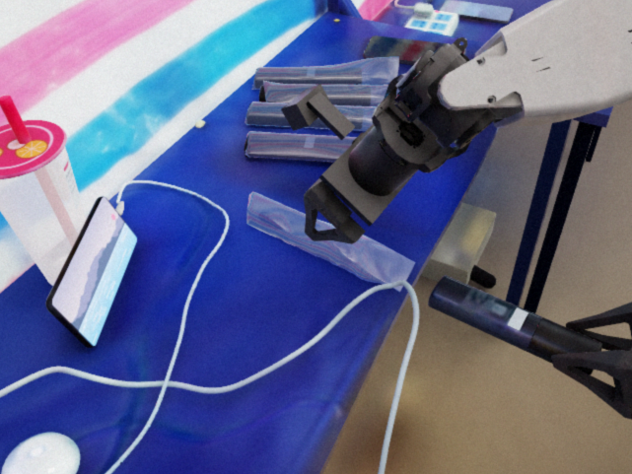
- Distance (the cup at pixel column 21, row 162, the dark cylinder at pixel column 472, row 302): 45.4 cm.
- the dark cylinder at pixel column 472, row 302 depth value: 64.1 cm.
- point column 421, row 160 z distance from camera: 55.2 cm.
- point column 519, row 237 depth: 180.2 cm.
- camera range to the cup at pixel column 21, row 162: 58.8 cm.
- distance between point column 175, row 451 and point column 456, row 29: 112.3 cm.
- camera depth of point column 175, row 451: 56.4 cm.
